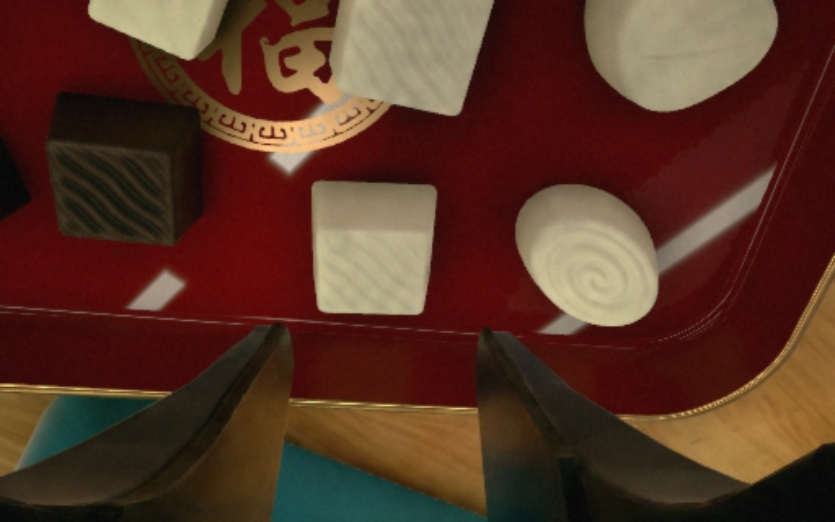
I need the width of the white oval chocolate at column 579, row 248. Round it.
3cm.
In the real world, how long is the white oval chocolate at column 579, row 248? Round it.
4cm.
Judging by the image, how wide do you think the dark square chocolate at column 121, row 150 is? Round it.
3cm.
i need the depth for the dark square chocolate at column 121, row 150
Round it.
15cm.
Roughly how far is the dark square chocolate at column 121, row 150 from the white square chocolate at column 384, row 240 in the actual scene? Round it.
5cm.
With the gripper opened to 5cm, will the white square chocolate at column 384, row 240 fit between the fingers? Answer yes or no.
Yes.
